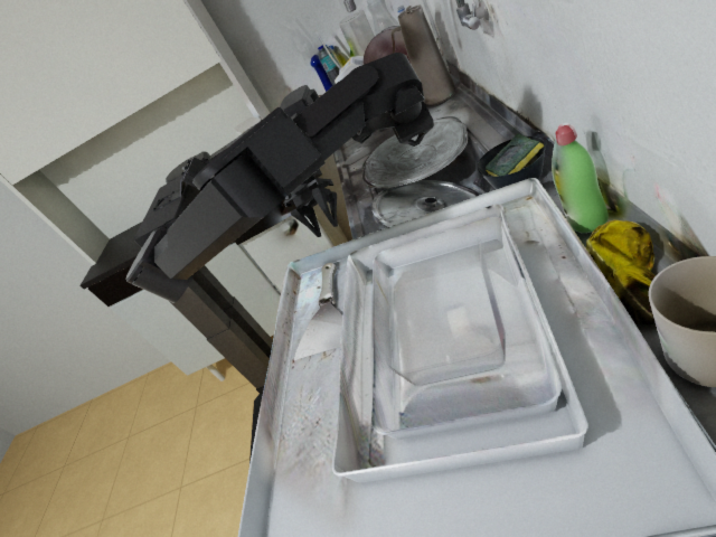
How far is the metal scraper located at column 329, row 339 from me, looking through this camera? Tell me briefly.
=> 857 millimeters from the camera.
How far is the green bottle located at column 578, row 172 from me, looking through this camera? Tell me briefly.
=> 756 millimeters from the camera.
How far is the spot at column 95, row 57 from me, looking through this camera? Tell me briefly.
=> 1587 millimeters from the camera.
How far is the clear plastic container located at column 445, row 292 from me, looking through this camera? Tell me briefly.
=> 819 millimeters from the camera.
How far is the spot at column 715, row 384 from me, looking through this camera? Tell me briefly.
=> 552 millimeters from the camera.
How far is the large round metal disc located at column 382, row 163 from me, looking through this camera? Tell me briefly.
=> 1415 millimeters from the camera.
Work out how far the large round metal disc located at column 382, row 163 is from the metal scraper located at column 329, row 339. Tell me briefly.
=> Roughly 728 millimeters in a straight line.
